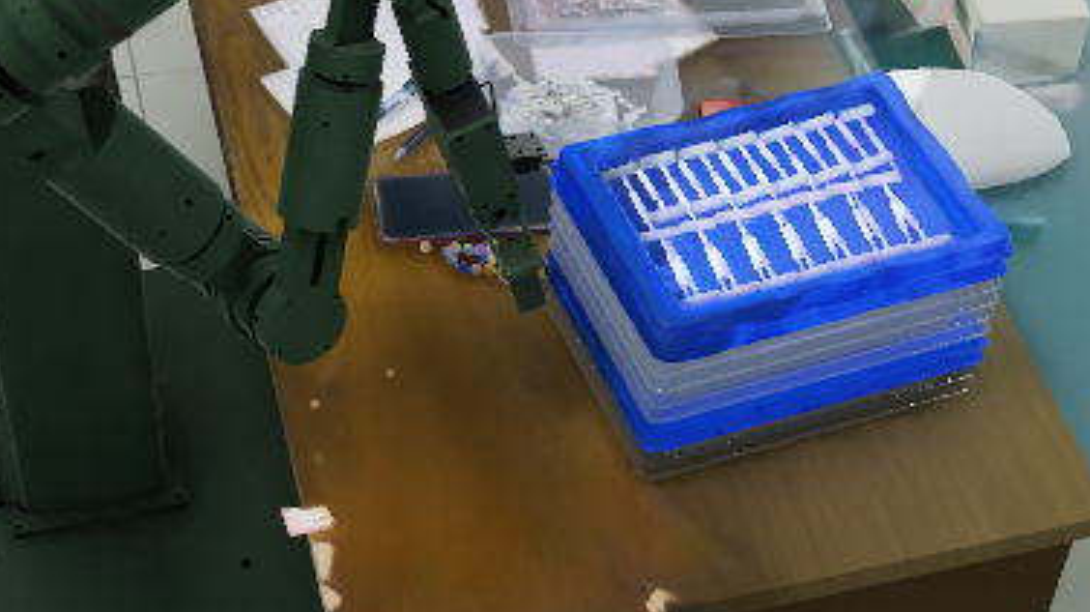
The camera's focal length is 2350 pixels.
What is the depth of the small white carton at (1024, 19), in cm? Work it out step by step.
True size ≈ 14.2 cm
Edges: (948, 24), (1089, 16)
Size in the image = √((1089 - 948)² + (24 - 16)²) = 141 px
Distance from the camera = focal length × true size / size in the image = 2350 × 14.2 / 141 = 236.7 cm
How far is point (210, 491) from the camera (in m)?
2.47
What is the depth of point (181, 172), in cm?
167.6
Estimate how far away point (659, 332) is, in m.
1.79
